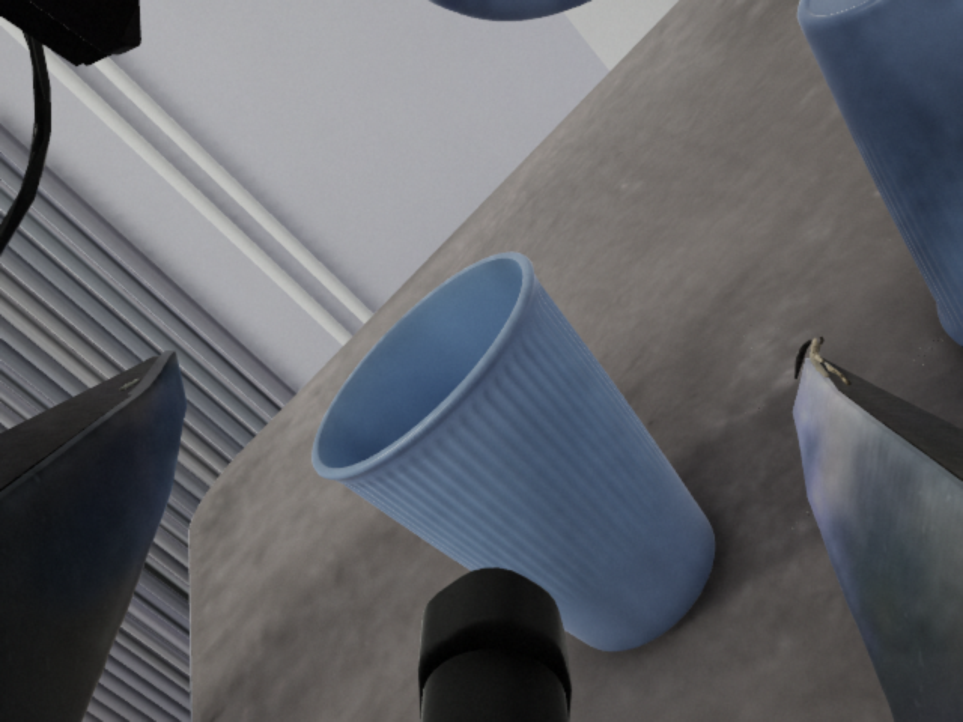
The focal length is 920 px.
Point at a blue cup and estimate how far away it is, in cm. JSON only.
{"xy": [578, 473], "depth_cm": 24.1}
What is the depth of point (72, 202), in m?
1.26
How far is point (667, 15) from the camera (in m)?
0.77
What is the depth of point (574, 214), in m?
0.58
